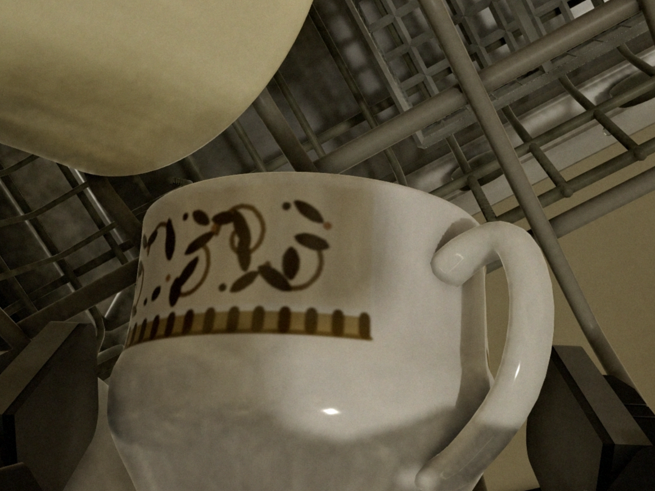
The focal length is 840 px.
the white cup @ 316,306 distance from viewpoint:
12 centimeters
the spot at 308,365 depth (from camera):
12 centimeters
the spot at 229,350 camera depth:
12 centimeters
the spot at 267,400-the spot at 25,180 closer to camera:
the spot at 267,400
the spot at 67,367 or the spot at 597,160 in front:
the spot at 67,367
